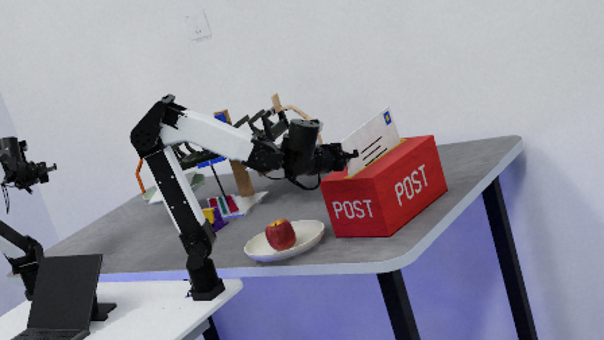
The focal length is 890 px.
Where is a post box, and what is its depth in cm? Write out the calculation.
Position in the image: (417, 188)
Edges: (330, 220), (440, 164)
Apparent size = √((440 − 330)² + (220 − 164)²) = 123 px
Real size ≈ 29.9 cm
Distance = focal length × real size / apparent size = 890 × 29.9 / 123 = 216.3 cm
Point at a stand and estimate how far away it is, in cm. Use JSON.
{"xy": [244, 186], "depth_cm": 260.3}
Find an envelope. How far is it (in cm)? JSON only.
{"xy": [375, 146], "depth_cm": 204.0}
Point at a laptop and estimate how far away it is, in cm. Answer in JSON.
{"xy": [55, 331], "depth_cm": 203.7}
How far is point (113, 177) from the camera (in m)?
3.386
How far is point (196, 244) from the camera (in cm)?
190.6
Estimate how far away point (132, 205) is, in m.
3.029
